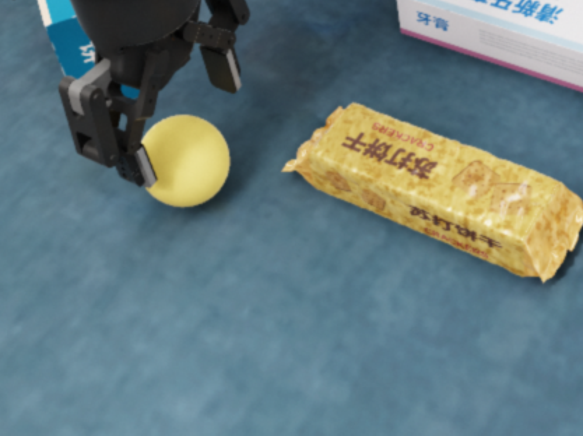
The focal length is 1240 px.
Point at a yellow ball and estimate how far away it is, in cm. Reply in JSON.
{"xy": [196, 154], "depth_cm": 81.0}
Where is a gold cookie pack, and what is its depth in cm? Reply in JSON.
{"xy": [480, 215], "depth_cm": 76.6}
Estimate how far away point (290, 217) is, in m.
0.832
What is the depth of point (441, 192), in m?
0.784
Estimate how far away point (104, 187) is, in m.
0.870
